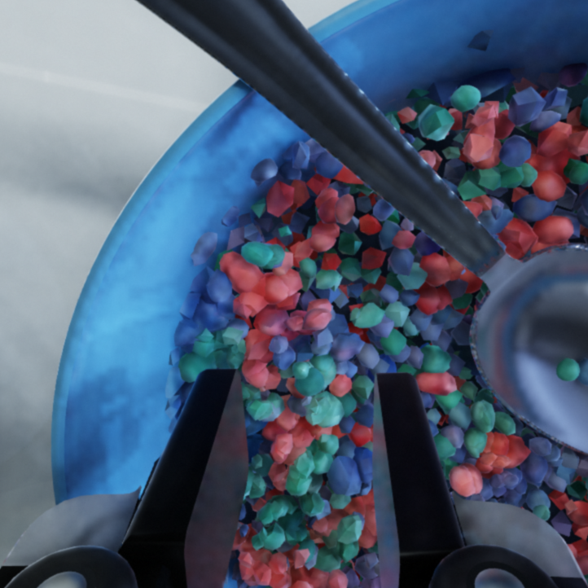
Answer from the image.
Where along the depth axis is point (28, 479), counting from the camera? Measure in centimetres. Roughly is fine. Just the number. 18
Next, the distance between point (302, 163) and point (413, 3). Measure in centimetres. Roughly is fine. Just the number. 3
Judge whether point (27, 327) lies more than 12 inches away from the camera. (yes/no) no
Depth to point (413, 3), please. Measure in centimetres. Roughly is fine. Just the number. 7
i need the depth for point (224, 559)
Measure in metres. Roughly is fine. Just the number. 0.08
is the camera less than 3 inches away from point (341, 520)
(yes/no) no
